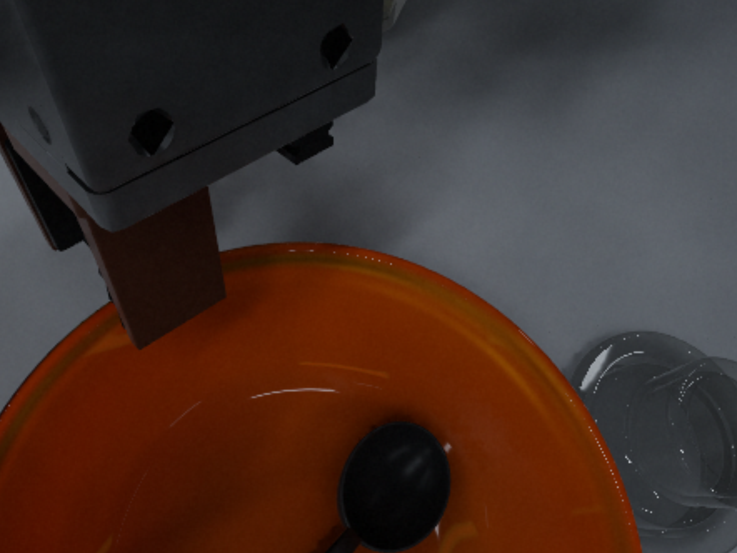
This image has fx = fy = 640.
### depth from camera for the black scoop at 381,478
23.4 cm

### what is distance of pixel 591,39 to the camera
39.2 cm

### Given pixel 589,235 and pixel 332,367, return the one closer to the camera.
Pixel 332,367

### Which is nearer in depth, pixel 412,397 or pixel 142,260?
Pixel 142,260

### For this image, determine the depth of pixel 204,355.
21.2 cm

